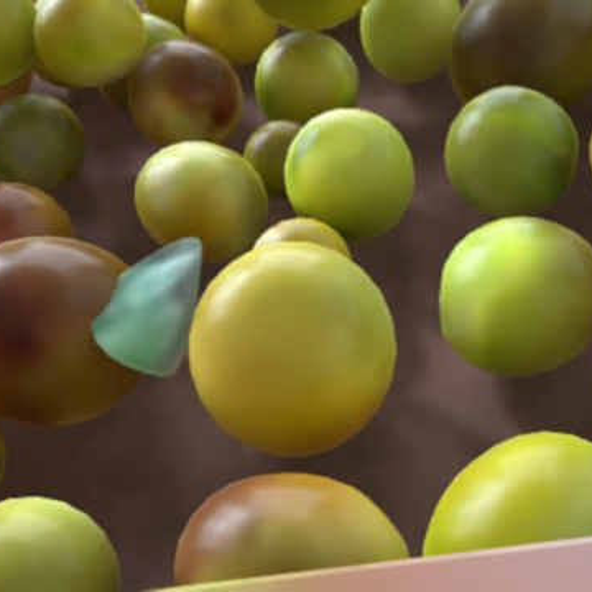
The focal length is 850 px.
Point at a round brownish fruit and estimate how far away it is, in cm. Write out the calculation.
Pixel: (166, 107)
Opposite edges: (128, 96), (241, 90)
Size in the image = sqrt((241 - 128)^2 + (96 - 90)^2) = 113 px
Actual size ≈ 3.4 cm
Distance = focal length * actual size / size in the image = 850 * 3.4 / 113 = 25.6 cm
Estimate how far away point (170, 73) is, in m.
0.248
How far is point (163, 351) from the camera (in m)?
0.177
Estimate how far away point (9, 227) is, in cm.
21.5
